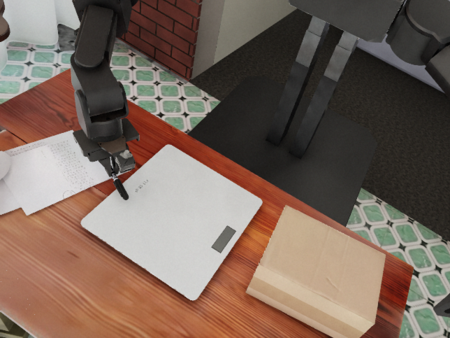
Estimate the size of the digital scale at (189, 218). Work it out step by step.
Actual size ≈ 26.2 cm
Edge pixels: (125, 181), (229, 252)
Apparent size = sqrt((229 - 125)^2 + (252 - 181)^2) = 126 px
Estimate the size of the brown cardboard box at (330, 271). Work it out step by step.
Actual size ≈ 21.1 cm
Edge pixels: (269, 240), (379, 296)
Apparent size = sqrt((379 - 269)^2 + (296 - 240)^2) = 123 px
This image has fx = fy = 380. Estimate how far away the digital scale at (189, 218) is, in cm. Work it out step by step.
Depth = focal length * actual size / apparent size = 380 * 26.2 / 126 = 79.0 cm
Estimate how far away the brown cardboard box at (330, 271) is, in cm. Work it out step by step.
Depth = focal length * actual size / apparent size = 380 * 21.1 / 123 = 65.2 cm
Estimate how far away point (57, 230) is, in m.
0.716
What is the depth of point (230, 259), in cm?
76.2
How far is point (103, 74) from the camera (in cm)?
65.8
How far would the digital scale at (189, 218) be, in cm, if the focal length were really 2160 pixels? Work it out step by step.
Depth = focal length * actual size / apparent size = 2160 * 26.2 / 126 = 449.1 cm
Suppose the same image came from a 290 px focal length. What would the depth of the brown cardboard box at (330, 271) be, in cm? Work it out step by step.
Depth = focal length * actual size / apparent size = 290 * 21.1 / 123 = 49.7 cm
